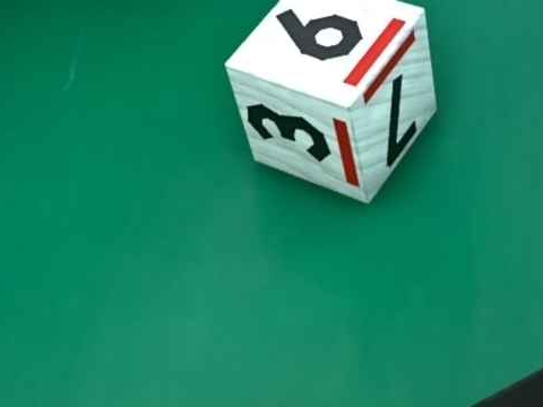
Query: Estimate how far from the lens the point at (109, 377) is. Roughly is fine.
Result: 9 inches
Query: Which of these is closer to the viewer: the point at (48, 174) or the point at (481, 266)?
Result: the point at (481, 266)
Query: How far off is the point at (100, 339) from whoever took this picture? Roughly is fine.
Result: 9 inches
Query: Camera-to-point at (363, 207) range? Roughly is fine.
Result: 10 inches
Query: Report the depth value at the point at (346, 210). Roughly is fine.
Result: 10 inches
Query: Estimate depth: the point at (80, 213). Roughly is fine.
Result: 10 inches
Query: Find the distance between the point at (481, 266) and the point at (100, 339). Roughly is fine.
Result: 3 inches
